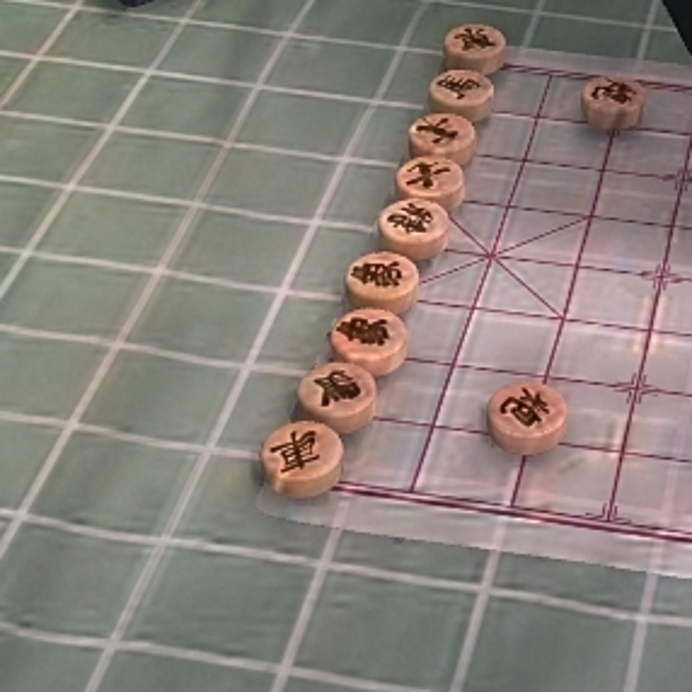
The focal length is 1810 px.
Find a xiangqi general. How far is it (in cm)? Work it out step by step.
Position in the image: (405, 228)
Opposite edges: (378, 229), (450, 229)
Apparent size = 450 − 378 = 72 px
True size ≈ 2.5 cm
Depth = focal length × true size ÷ apparent size = 1810 × 2.5 ÷ 72 = 62.8 cm
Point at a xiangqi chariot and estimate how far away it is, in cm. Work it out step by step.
Position in the image: (303, 443)
Opposite edges: (261, 459), (343, 459)
Apparent size = 343 − 261 = 82 px
True size ≈ 2.4 cm
Depth = focal length × true size ÷ apparent size = 1810 × 2.4 ÷ 82 = 53.0 cm
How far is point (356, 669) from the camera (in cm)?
50.1
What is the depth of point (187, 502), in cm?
54.8
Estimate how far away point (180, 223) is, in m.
0.651
